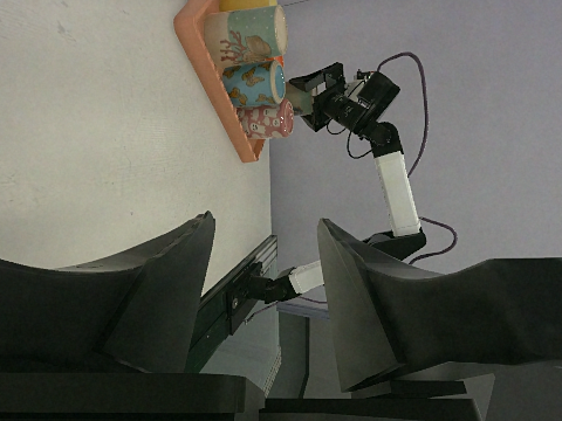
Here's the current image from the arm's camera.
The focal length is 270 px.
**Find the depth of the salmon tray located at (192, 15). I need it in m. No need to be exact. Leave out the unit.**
0.44

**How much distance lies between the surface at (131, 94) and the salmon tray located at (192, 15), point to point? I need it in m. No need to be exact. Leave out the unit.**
0.18

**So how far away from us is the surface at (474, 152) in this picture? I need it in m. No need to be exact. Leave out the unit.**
0.78

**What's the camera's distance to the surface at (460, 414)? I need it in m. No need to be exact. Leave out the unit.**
0.07

